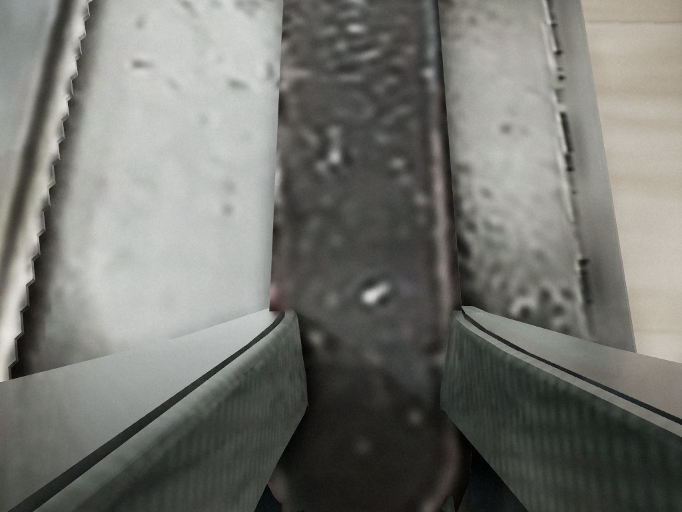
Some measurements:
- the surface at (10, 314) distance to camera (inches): 3.1
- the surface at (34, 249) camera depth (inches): 3.2
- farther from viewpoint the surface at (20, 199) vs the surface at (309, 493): surface at (20, 199)
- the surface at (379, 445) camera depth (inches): 2.6
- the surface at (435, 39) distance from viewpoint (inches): 3.3
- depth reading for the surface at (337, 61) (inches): 3.3
